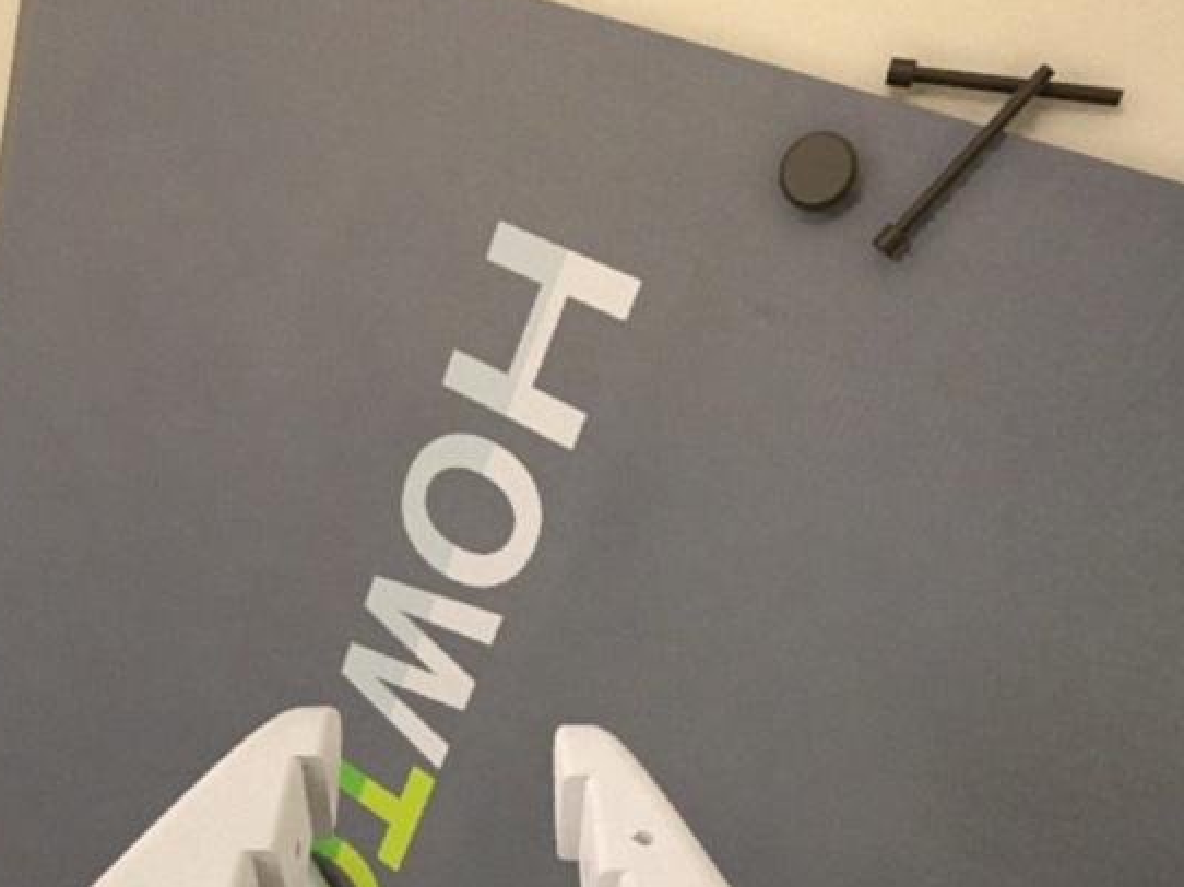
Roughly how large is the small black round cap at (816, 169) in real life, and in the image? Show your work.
Real size ≈ 1.6 cm
Endpoints: (801, 138), (836, 207)
Size in pixels = √((836 - 801)² + (207 - 138)²) = 77 px
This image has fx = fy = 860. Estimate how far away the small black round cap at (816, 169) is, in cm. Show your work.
Depth = focal length × real size / size in pixels = 860 × 1.6 / 77 = 17.9 cm
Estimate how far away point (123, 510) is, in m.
0.285
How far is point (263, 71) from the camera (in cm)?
23.5
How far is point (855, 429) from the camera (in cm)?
18.6
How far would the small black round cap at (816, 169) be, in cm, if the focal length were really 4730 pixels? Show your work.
Depth = focal length × real size / size in pixels = 4730 × 1.6 / 77 = 98.3 cm
